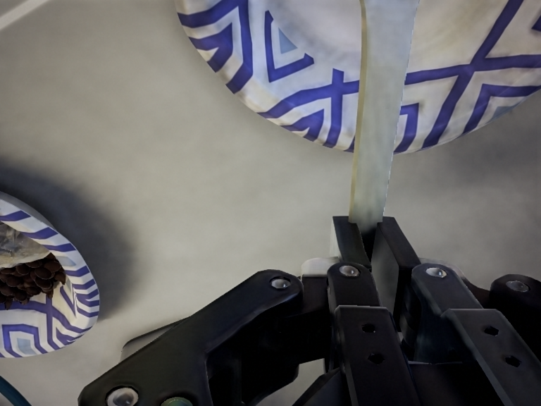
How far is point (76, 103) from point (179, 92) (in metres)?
0.05

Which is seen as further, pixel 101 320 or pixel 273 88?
pixel 101 320

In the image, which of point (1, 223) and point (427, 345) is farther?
point (1, 223)

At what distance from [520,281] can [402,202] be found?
16.1 centimetres

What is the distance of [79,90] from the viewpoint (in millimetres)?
231

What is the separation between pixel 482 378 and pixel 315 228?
8.24 inches

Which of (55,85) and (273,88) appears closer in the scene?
(273,88)

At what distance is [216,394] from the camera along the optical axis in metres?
0.11

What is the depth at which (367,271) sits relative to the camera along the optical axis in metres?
0.13

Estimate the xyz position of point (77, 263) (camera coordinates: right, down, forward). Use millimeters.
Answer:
(-103, 32, 262)

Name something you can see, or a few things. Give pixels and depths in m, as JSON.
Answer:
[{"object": "white plastic spoon", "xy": [392, 57], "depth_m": 0.133}]

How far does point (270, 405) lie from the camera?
0.885 feet

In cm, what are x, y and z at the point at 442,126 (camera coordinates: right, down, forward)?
(7.1, -3.2, 20.2)

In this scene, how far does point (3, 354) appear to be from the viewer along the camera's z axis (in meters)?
0.32

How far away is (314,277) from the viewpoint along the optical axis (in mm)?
133

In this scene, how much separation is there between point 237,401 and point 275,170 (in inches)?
6.61

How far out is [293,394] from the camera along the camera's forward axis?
0.876ft

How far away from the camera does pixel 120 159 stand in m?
0.26
